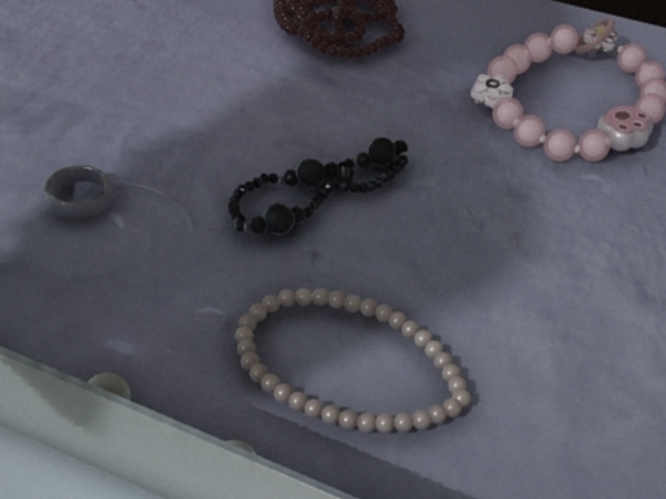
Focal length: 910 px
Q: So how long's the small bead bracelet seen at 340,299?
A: Roughly 0.075 m.
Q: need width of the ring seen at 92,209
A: About 0.022 m.
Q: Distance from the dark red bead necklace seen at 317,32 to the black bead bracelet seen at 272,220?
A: I get 0.132 m.
